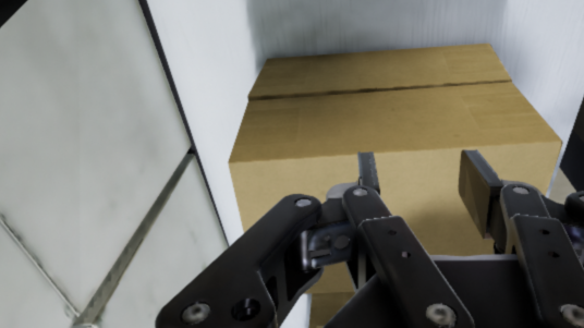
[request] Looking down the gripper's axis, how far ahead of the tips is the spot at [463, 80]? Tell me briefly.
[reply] Approximately 15.6 cm.
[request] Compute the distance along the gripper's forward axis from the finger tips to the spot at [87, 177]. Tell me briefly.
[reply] 9.8 cm or so.
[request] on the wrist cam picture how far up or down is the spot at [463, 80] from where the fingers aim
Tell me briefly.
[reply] Jog 1.0 cm up.
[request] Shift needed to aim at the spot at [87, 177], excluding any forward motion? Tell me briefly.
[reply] Needs 22.5 cm left and 5.2 cm down to point at the spot at [87, 177].
